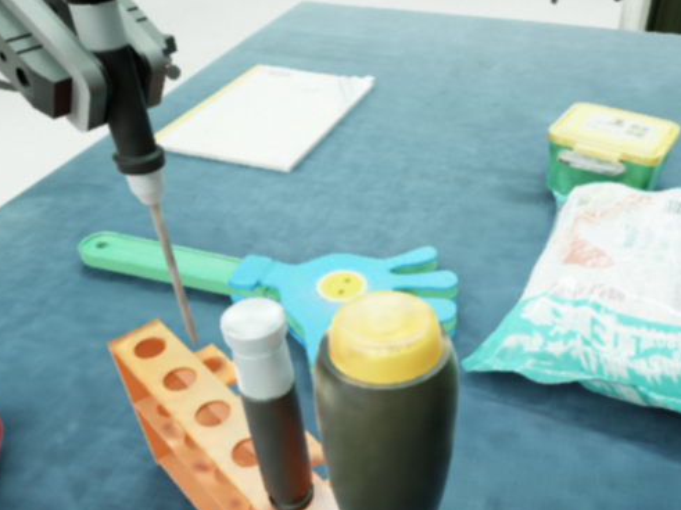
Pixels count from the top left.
Q1. Where along the depth axis is the white notepad seen at (232, 119), counting from the camera?
A1. 662 mm, roughly.

Q2. Along the viewing direction, how far away is the dark brown screwdriver seen at (400, 356)?
A2. Looks like 120 mm.

Q3. how far away is the spot at (615, 198) from the camera in this shot
A3. The spot at (615, 198) sits about 422 mm away.

Q4. Compared to the spot at (380, 408), how much farther from the lens is the spot at (585, 352)?
A4. 207 mm more distance.

